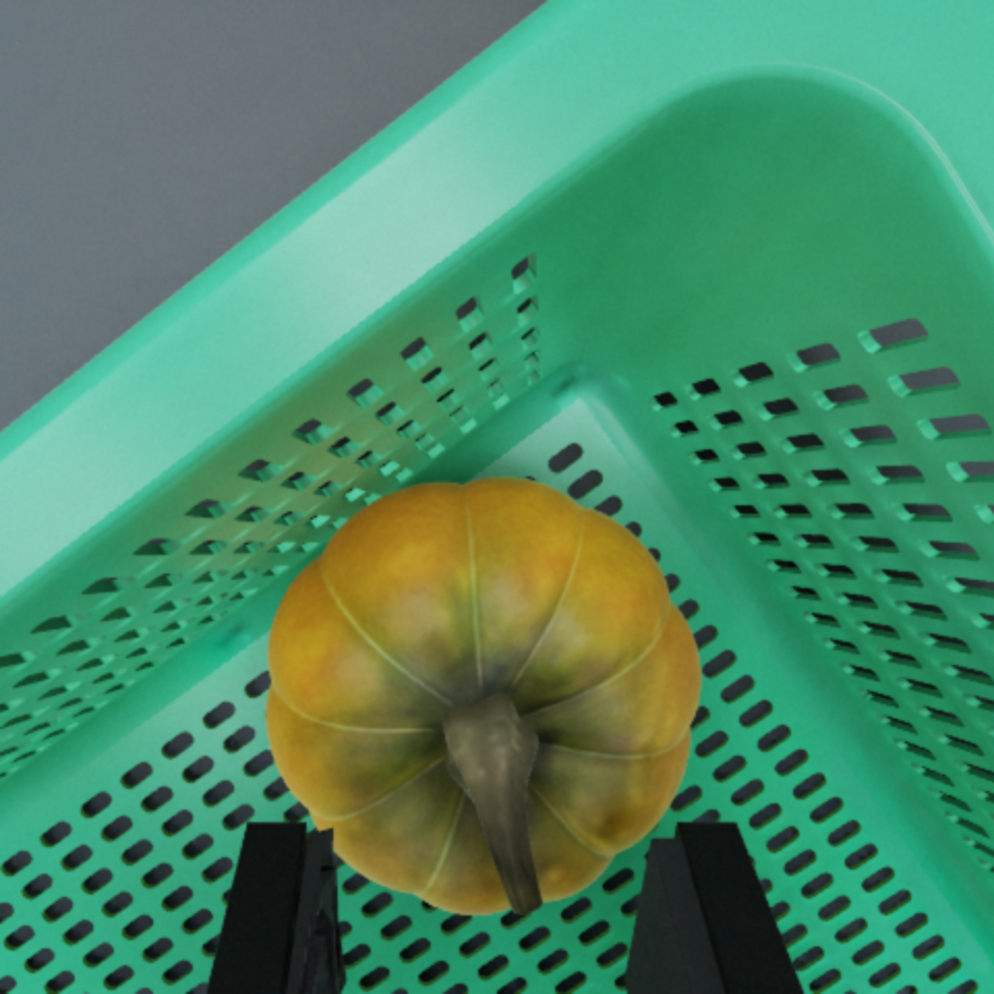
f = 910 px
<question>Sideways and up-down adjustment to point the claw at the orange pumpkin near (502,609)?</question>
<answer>Right by 0.5cm; up by 0.6cm.</answer>
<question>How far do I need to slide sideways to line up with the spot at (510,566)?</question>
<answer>Right by 0.6cm.</answer>
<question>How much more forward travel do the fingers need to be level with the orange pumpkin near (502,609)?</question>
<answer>4.9cm.</answer>
